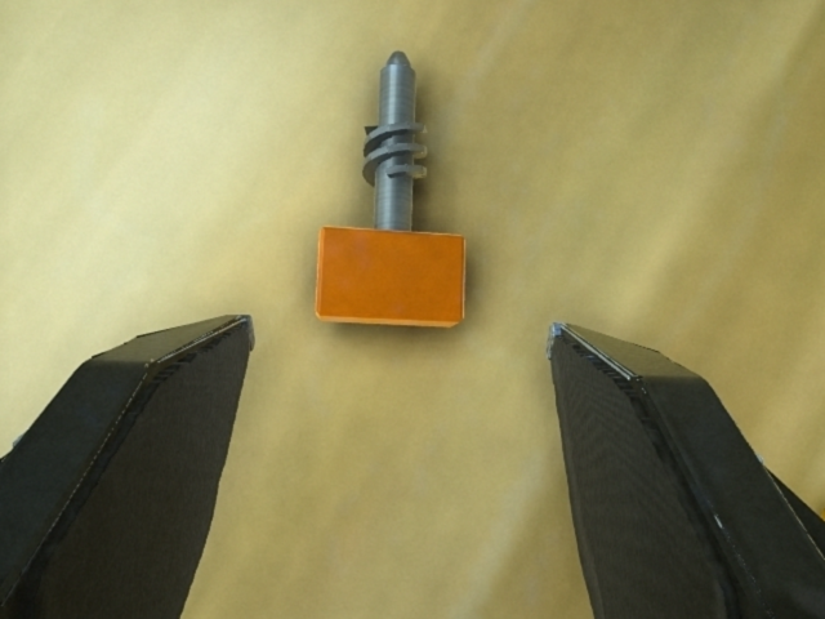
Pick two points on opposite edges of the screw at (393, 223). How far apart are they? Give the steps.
Physical size ≈ 5.2 cm
Opposite edges: (389, 323), (401, 51)
Size in pixels = sqrt((401 - 389)^2 + (323 - 51)^2) = 272 px
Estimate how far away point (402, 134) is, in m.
0.108
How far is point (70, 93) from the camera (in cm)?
11.9
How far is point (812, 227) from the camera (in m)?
0.116
